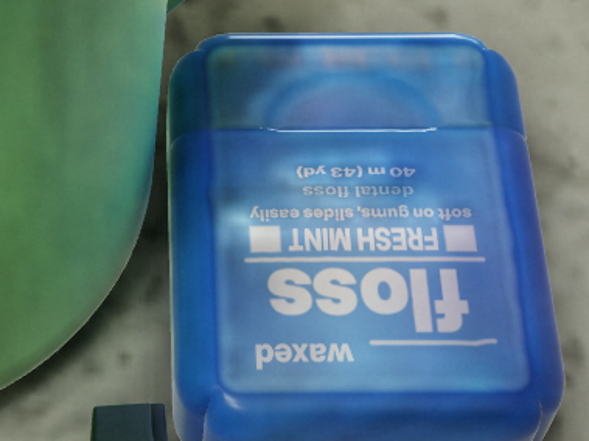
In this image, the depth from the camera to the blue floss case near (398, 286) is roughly 17.6 cm.
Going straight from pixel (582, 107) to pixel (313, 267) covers 5.2 cm.
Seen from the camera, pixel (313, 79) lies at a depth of 19.0 cm.
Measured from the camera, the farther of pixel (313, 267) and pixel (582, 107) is pixel (582, 107).
